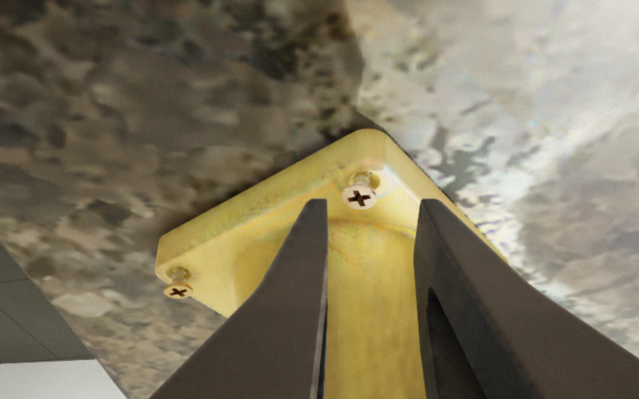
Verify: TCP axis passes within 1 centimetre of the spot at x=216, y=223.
no
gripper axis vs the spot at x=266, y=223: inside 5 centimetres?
yes
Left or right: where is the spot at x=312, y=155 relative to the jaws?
left
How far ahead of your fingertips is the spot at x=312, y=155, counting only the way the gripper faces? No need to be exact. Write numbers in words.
two centimetres
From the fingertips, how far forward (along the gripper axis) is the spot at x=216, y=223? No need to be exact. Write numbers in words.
two centimetres
